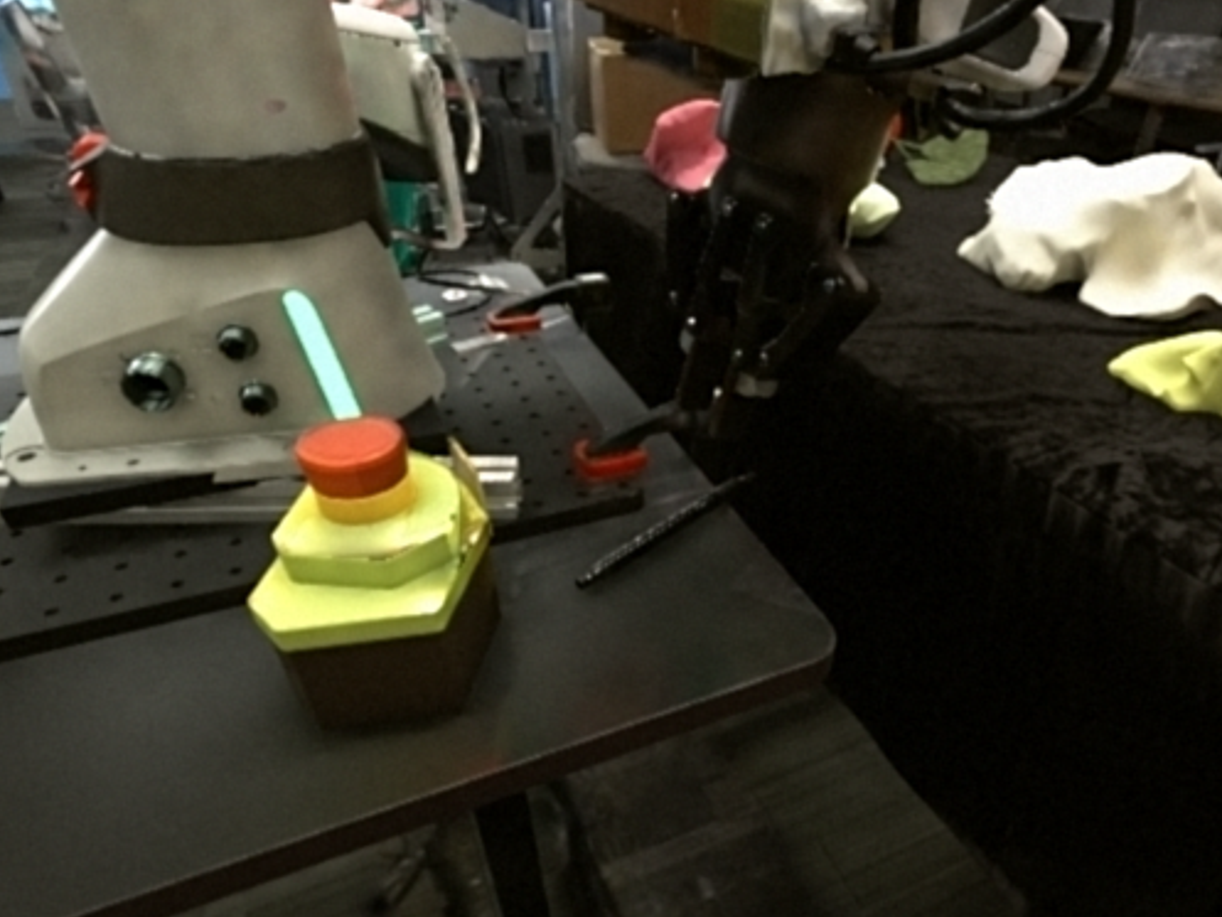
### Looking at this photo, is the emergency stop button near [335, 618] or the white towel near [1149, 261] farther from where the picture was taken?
the white towel

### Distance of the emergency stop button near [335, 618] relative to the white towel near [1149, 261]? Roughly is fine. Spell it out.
sixty-five centimetres

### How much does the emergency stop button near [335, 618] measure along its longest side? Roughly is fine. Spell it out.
thirteen centimetres

